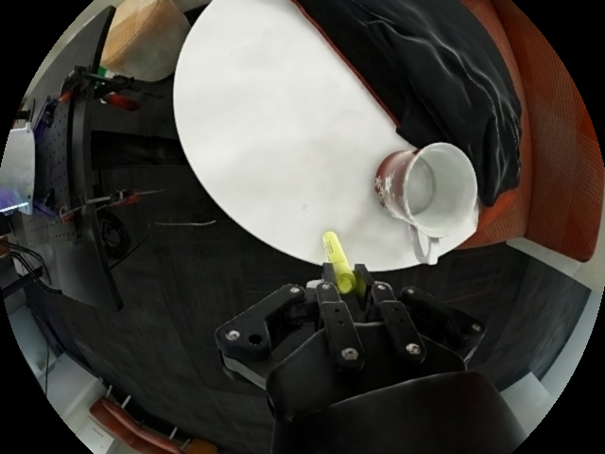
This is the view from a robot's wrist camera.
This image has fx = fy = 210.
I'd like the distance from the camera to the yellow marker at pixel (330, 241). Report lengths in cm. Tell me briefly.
I'd estimate 22.5 cm.
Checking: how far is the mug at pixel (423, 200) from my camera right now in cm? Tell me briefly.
The mug at pixel (423, 200) sits about 25.5 cm away.
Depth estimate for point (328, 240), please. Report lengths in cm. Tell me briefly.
That's 23.1 cm.
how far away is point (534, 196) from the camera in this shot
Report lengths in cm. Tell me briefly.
Estimated at 46.3 cm.
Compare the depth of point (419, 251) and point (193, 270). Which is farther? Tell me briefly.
That would be point (193, 270).
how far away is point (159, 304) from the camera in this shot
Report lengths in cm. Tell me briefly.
Looks like 117.7 cm.
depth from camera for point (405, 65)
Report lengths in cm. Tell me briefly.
Maybe 17.8 cm.
